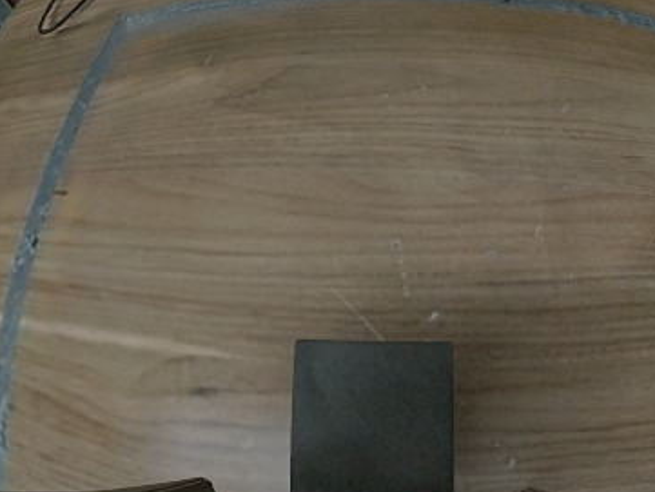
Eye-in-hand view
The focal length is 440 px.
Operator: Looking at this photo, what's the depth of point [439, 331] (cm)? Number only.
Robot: 18.6
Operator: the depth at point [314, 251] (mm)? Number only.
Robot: 208
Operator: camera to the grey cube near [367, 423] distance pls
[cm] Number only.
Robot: 12.9
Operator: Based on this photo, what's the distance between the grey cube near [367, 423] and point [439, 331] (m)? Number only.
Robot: 0.070
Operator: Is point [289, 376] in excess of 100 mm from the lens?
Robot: yes
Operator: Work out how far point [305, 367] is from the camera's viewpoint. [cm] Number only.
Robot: 13.8
